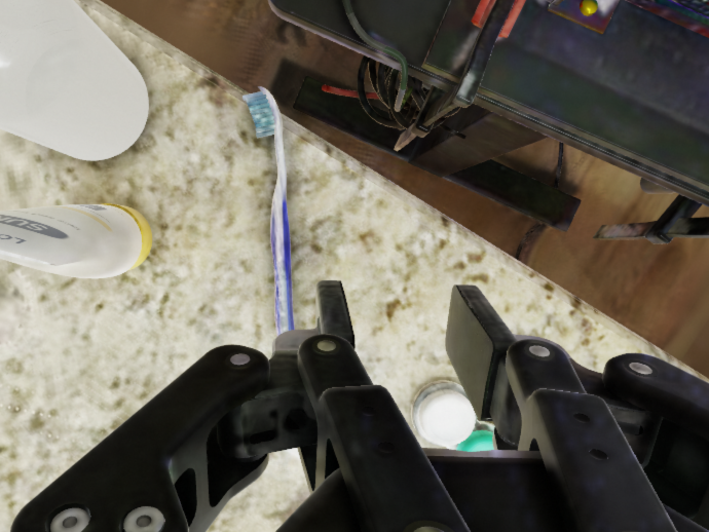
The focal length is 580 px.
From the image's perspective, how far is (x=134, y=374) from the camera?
1.062ft

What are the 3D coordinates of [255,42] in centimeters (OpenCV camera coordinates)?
(-21.0, -46.9, 119.2)

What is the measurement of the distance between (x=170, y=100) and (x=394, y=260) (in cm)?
15.7

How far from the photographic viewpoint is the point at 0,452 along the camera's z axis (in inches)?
12.50

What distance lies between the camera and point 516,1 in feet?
1.418

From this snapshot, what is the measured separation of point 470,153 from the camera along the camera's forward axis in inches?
35.82

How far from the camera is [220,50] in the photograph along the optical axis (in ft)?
3.889

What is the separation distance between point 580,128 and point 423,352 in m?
0.223

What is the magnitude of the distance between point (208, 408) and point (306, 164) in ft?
0.793

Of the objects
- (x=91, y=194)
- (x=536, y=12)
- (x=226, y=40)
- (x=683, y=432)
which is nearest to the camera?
(x=683, y=432)

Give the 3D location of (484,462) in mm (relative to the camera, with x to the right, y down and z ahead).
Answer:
(21, 32, 96)

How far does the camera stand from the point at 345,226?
1.090ft

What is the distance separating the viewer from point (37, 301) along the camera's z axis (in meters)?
0.315

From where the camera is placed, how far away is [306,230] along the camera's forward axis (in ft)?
1.083

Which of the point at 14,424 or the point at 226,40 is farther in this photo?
the point at 226,40

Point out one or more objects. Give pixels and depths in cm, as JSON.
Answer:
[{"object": "large white tube", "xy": [94, 229], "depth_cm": 22.4}]

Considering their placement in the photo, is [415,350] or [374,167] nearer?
[415,350]

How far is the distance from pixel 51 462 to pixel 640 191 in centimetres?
127.7
